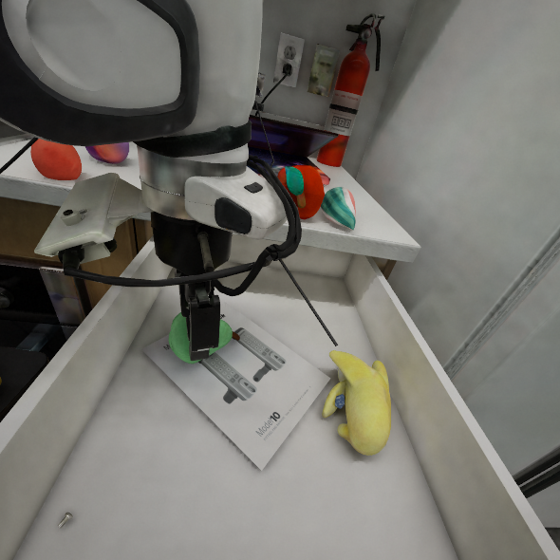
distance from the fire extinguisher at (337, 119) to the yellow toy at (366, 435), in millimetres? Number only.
809
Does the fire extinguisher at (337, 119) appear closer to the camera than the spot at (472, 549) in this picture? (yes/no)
no
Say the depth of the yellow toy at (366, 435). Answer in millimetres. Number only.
276
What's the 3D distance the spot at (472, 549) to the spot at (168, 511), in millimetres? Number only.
268
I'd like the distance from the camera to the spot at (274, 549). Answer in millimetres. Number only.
227
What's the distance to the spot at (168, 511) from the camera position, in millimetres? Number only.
234
